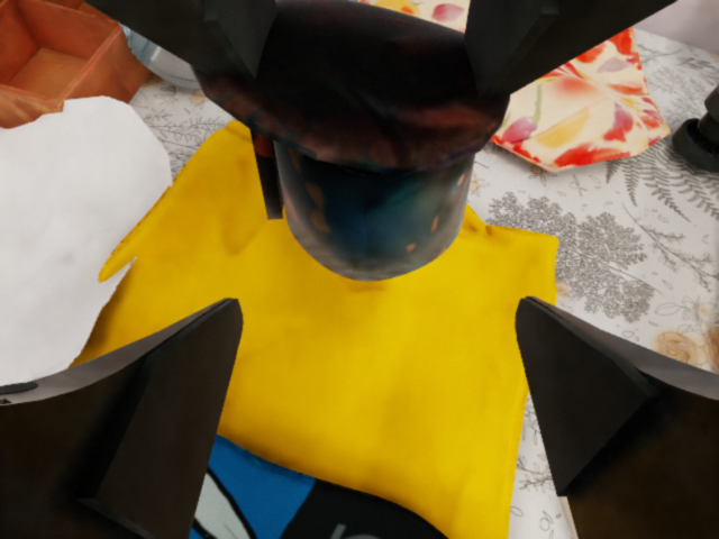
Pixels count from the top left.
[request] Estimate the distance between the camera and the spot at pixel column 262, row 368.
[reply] 276 millimetres from the camera.
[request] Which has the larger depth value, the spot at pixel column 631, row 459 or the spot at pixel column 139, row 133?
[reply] The spot at pixel column 139, row 133, it's more distant.
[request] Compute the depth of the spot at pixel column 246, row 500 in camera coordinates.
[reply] Maybe 228 millimetres.
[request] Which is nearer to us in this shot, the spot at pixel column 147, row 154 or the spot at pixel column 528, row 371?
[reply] It's the spot at pixel column 528, row 371.
